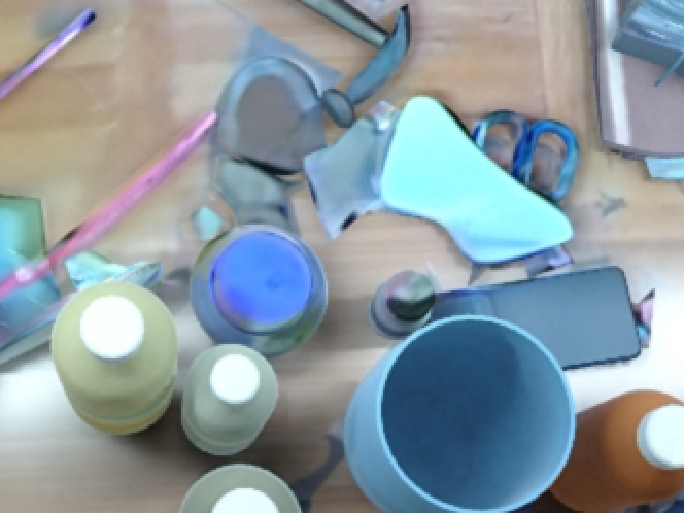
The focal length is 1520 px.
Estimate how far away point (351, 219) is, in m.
1.224
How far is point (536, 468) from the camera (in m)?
1.043
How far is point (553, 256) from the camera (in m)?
1.222
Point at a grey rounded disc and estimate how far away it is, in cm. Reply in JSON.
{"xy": [277, 104], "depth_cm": 124.6}
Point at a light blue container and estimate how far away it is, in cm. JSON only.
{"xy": [431, 408], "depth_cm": 118.6}
